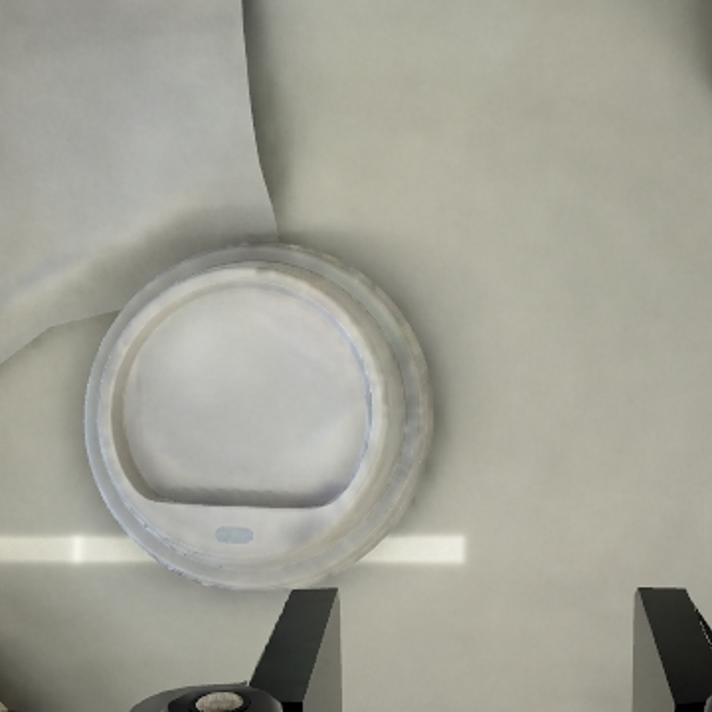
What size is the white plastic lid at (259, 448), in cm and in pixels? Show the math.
Actual size: about 9.0 cm
Endpoints: (259, 241), (259, 592)
Size in the image = 592 - 241 = 351 px
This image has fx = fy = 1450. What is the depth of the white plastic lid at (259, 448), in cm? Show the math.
Depth = focal length * actual size / size in the image = 1450 * 9.0 / 351 = 37.2 cm
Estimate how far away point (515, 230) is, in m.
0.381
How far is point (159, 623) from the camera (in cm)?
37.7
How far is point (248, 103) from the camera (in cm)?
37.7
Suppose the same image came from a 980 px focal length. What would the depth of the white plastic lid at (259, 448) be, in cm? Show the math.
Depth = focal length * actual size / size in the image = 980 * 9.0 / 351 = 25.1 cm
